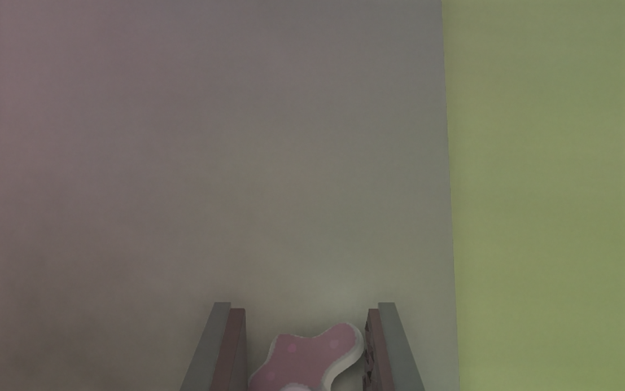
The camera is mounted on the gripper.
point [386, 160] observed depth: 170 millimeters
camera depth of point [397, 128]: 173 millimeters
d(point [12, 317], point [397, 128]): 104 millimeters
depth to point [346, 70]: 177 millimeters
camera depth of point [12, 317]: 158 millimeters
depth to point [116, 86]: 175 millimeters
